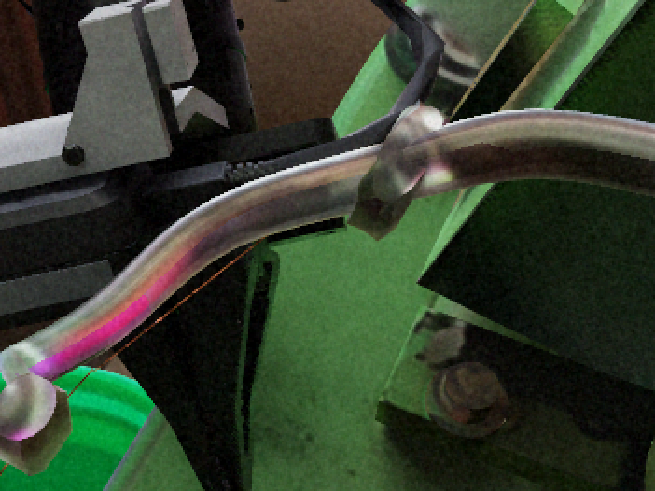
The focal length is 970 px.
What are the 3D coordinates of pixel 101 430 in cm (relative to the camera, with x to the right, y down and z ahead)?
(-18.6, 15.2, 79.8)

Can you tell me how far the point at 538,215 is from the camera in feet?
0.931

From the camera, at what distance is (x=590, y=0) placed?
0.311m

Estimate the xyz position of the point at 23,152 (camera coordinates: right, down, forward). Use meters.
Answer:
(-0.063, -0.019, 0.202)

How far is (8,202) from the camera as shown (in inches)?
7.71

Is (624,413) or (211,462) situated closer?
(211,462)

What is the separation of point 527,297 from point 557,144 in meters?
0.163

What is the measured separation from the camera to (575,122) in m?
0.160

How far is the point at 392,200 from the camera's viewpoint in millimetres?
156

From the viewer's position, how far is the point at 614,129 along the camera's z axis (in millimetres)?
158

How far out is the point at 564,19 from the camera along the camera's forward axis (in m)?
0.262

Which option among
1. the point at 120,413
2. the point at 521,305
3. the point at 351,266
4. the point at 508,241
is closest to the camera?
the point at 508,241

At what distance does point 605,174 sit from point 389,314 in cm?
20.9

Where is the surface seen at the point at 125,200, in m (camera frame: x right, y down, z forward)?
(-0.040, -0.009, 0.193)

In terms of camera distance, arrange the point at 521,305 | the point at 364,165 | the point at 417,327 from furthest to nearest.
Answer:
the point at 417,327 > the point at 521,305 > the point at 364,165

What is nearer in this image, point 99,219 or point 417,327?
point 99,219

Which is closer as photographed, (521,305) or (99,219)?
(99,219)

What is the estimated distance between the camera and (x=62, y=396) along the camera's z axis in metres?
0.127

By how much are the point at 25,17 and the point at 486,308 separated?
24.73 inches

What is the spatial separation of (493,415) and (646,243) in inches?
3.12

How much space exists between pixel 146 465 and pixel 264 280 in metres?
0.082

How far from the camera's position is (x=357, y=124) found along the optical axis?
428 millimetres

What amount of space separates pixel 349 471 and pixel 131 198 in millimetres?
159
